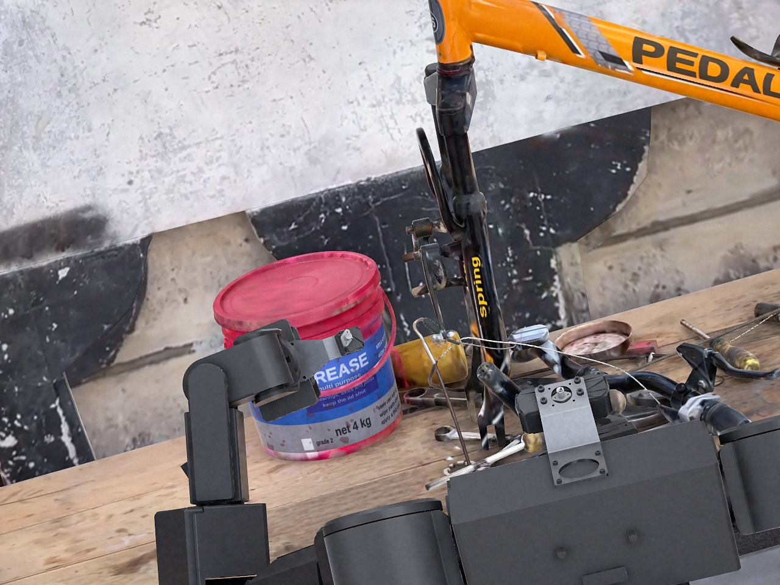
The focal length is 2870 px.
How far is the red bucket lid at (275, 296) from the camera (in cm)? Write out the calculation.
True size ≈ 20.7 cm
Edge pixels: (213, 312), (379, 271)
Size in the image = √((379 − 213)² + (312 − 271)²) = 171 px
Depth = focal length × true size ÷ size in the image = 2870 × 20.7 ÷ 171 = 347.4 cm
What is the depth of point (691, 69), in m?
3.34
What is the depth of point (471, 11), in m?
3.24
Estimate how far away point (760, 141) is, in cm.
378.5
